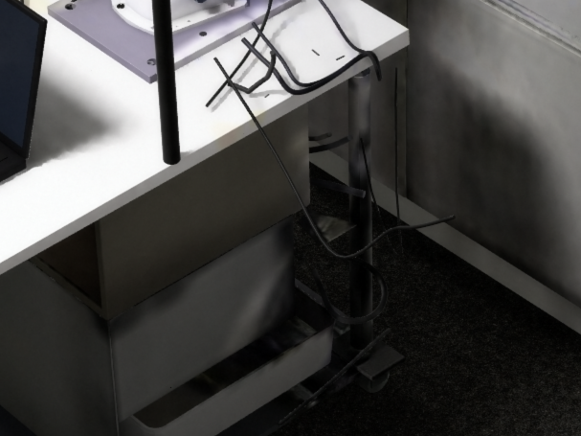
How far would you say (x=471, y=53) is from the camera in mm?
4527

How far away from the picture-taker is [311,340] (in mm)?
4436

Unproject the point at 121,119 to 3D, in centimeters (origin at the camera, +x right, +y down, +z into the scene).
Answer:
(-25.1, -14.6, 405.4)

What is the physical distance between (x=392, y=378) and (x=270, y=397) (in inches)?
13.35

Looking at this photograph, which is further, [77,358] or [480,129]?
[480,129]

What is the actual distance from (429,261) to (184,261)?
84.8cm

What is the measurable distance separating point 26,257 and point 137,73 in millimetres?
424

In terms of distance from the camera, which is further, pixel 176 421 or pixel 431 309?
pixel 431 309

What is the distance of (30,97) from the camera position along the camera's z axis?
391.1 centimetres

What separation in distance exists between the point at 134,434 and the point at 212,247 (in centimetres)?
33.7

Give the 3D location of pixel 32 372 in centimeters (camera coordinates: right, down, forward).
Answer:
(-41.8, 25.0, 443.3)

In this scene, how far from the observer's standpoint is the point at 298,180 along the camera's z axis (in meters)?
4.30

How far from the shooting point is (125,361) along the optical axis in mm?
4218

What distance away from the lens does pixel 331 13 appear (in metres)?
4.16

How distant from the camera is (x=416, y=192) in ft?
15.87

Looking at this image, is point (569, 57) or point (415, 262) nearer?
point (569, 57)

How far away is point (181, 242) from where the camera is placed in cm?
417.3
